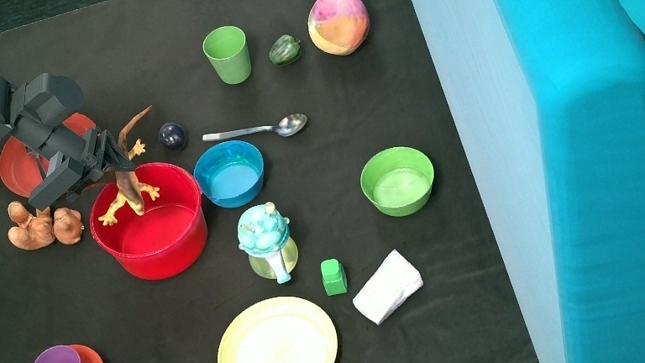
how long the green cup at <233, 67> is? Use m. Round it.
Roughly 0.1 m.
Give me the direct distance from the green bowl at <396, 173> to the green cup at <233, 67>. Use m. Round it.
Roughly 0.4 m.
Check whether the green cup at <233, 67> measures more than 0.036 m from side to side.
Yes.
